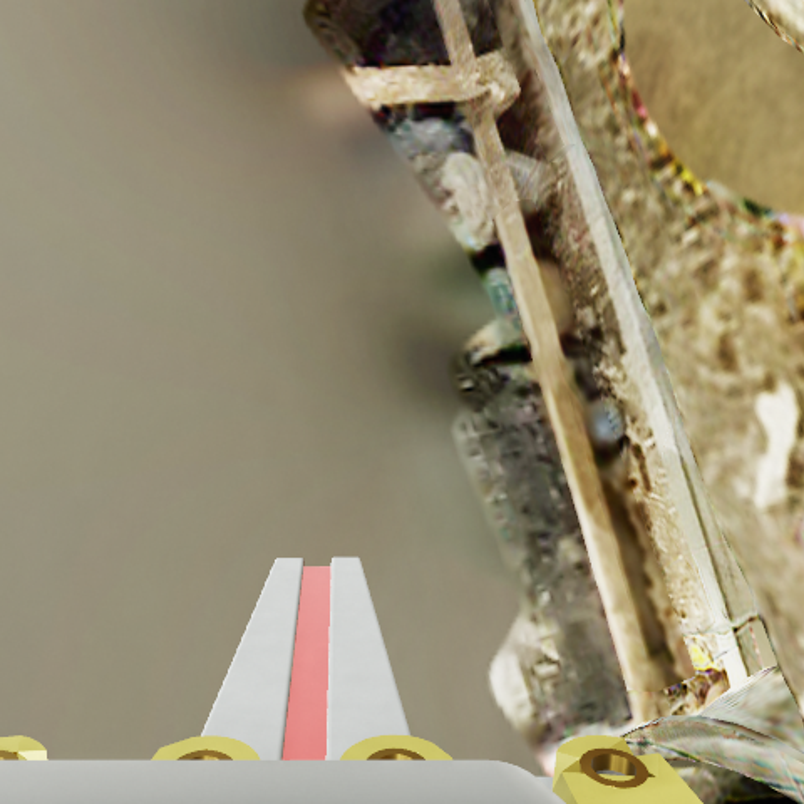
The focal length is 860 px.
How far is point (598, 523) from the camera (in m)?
1.403
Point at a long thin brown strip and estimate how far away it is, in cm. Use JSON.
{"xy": [600, 493], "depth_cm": 139.7}
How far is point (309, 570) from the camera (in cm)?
13.9
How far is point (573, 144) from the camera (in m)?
1.398
